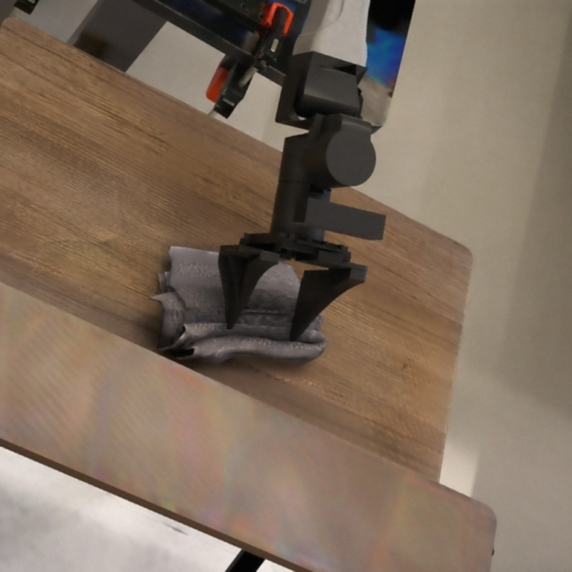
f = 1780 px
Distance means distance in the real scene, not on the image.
### Checking: how far is pixel x=520, y=151 from pixel x=501, y=241? A rough figure will do. Tell me briefly.
Straight line: 22 cm.

### For this photo, is pixel x=94, y=87 or pixel x=501, y=241 closer to the camera? Answer in a sentence.
That would be pixel x=94, y=87.

### How much farther than pixel x=477, y=509 is pixel x=520, y=151 from the camera? A rough figure will do. Tell me briefly.
Approximately 149 cm.

### Tell which is farther away: pixel x=353, y=181 or pixel x=112, y=59. Answer in a sentence.
That would be pixel x=112, y=59.

### Estimate how far from the lens pixel x=304, y=351 is. A rough figure will do. Answer in a sentence.
That's 191 cm.

